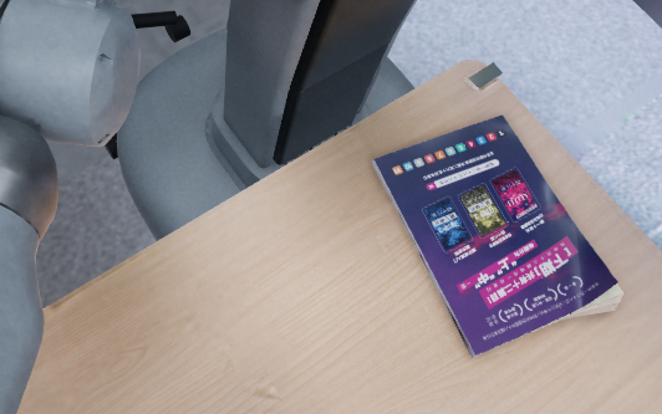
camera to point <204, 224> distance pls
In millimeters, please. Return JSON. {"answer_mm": 790}
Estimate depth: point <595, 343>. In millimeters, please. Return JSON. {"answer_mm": 778}
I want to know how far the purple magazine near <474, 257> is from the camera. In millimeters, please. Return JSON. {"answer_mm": 796}
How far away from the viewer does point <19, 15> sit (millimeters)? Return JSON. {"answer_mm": 370}
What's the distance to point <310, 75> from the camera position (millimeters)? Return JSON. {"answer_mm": 815}
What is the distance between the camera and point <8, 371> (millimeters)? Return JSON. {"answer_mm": 323}
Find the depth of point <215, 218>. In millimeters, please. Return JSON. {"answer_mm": 795}
